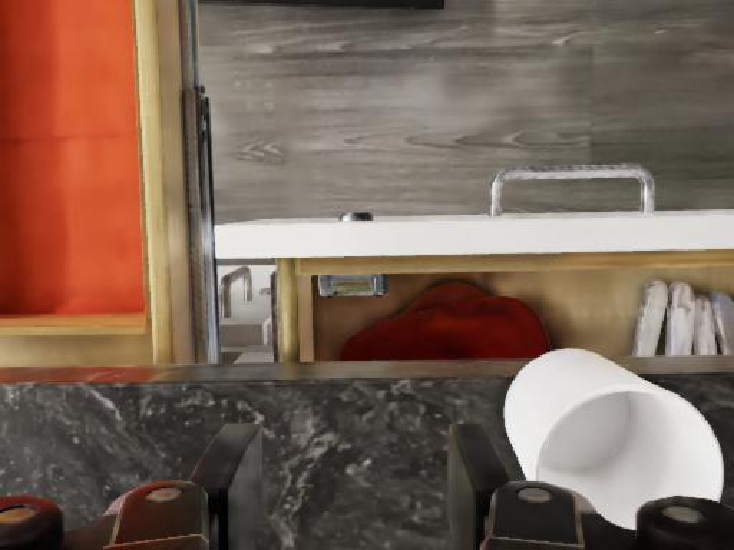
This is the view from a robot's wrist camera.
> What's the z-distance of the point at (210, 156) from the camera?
Around 47.9 centimetres.
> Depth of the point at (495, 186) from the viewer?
I'd say 46.3 centimetres.
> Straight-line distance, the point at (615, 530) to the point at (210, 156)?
Roughly 42.3 centimetres.
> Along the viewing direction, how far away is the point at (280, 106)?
Roughly 118.1 centimetres from the viewpoint.
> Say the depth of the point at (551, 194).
Maybe 118.8 centimetres.
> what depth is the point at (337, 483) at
35.3 centimetres from the camera.
